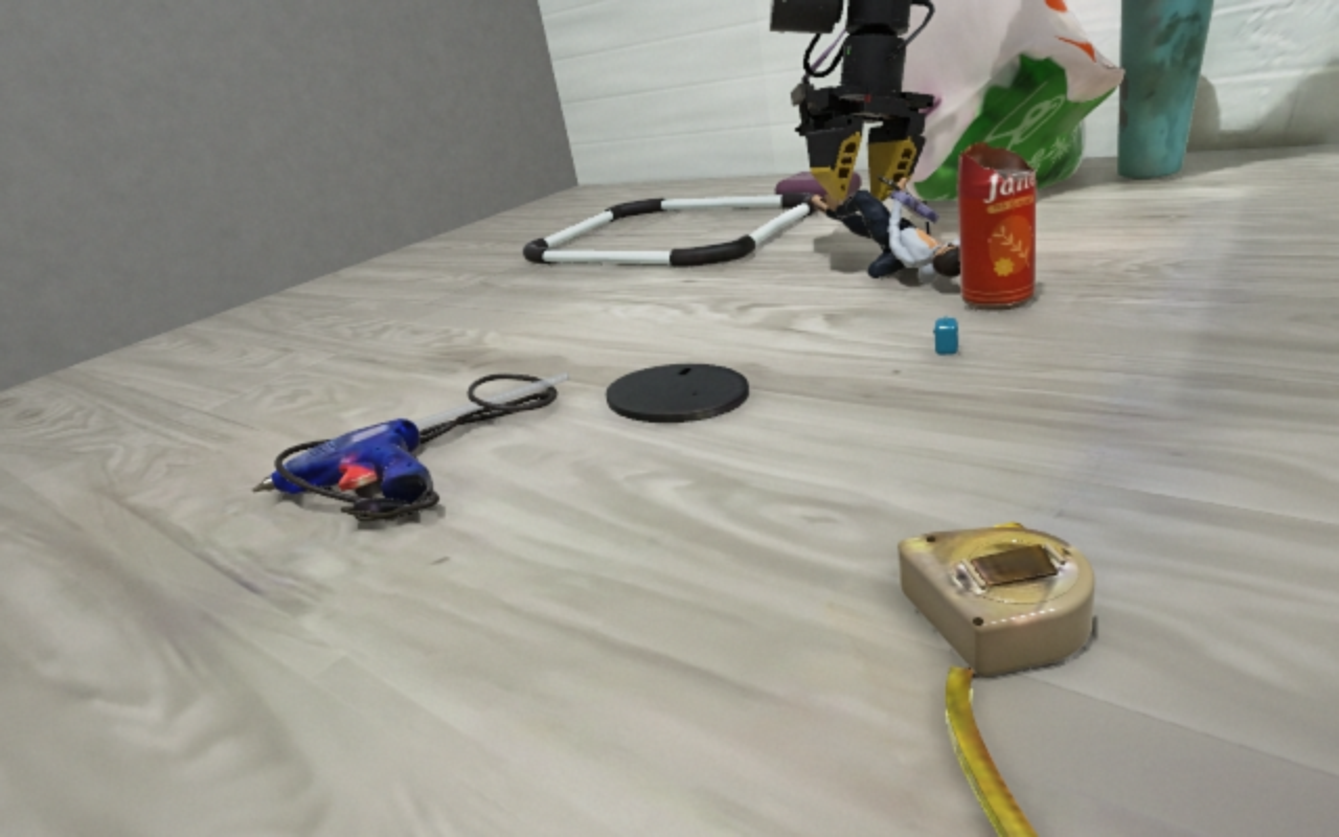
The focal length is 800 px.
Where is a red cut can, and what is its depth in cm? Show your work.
Location: (982, 227)
Edges: (996, 149), (996, 311)
Size in pixels = 311 − 149 = 162 px
True size ≈ 13.2 cm
Distance = focal length × true size / size in pixels = 800 × 13.2 / 162 = 65.2 cm
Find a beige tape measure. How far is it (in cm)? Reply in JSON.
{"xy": [976, 584], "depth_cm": 32.6}
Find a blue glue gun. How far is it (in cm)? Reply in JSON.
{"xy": [329, 469], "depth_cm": 57.2}
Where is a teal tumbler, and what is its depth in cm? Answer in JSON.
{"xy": [1160, 114], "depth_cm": 90.8}
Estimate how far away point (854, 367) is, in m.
0.61
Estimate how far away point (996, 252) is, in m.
0.63
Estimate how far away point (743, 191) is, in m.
1.32
